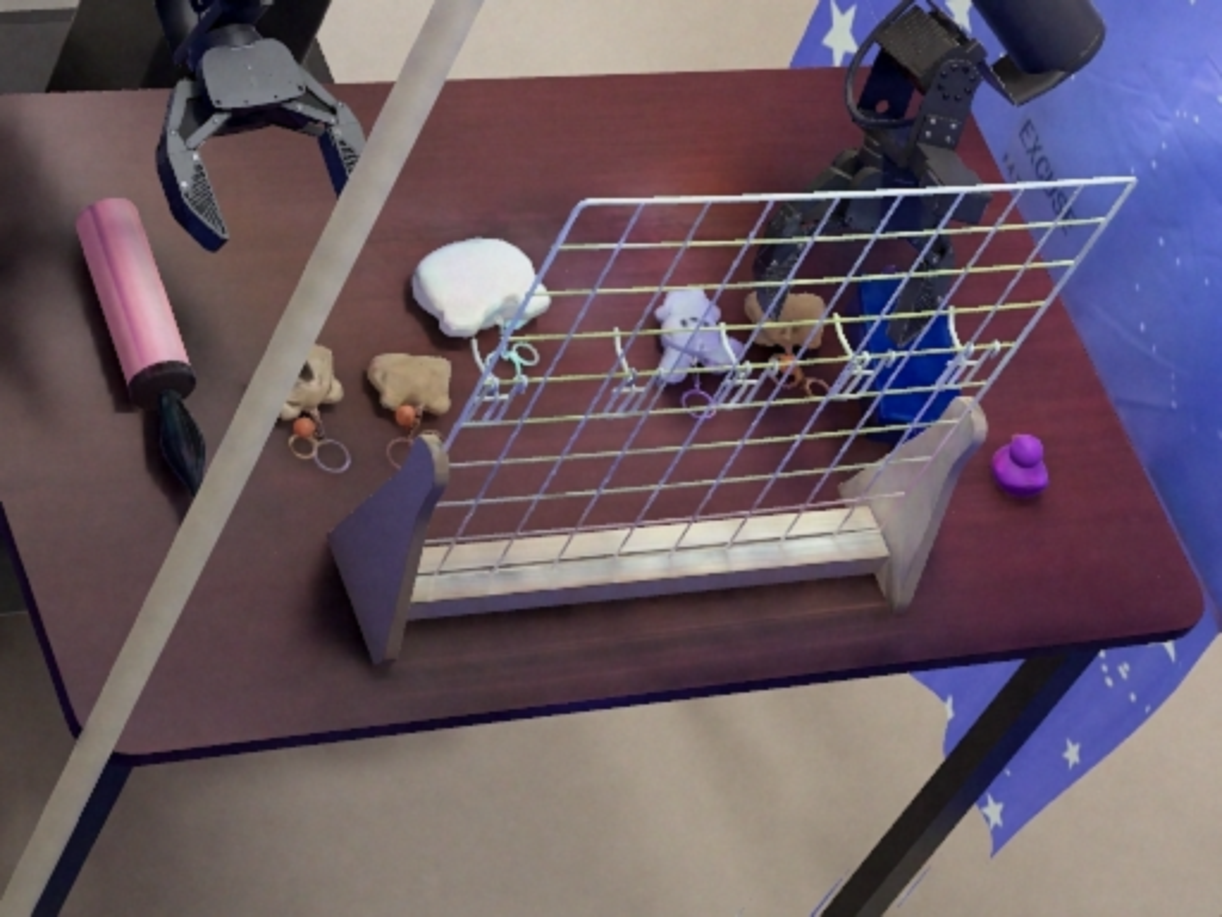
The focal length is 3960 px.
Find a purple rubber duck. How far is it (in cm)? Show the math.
Location: (1010, 469)
Endpoints: (1019, 434), (1019, 496)
Apparent size = 496 - 434 = 62 px
Actual size ≈ 5.0 cm
Distance from the camera = focal length * actual size / apparent size = 3960 * 5.0 / 62 = 319.4 cm
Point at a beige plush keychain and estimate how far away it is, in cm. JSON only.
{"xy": [387, 373], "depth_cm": 304.5}
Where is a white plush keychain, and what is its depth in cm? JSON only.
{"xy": [452, 275], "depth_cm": 311.1}
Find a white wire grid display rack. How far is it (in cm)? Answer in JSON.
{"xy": [612, 564], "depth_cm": 300.9}
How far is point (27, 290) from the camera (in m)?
3.003
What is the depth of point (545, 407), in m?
3.120
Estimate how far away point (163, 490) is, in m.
2.939
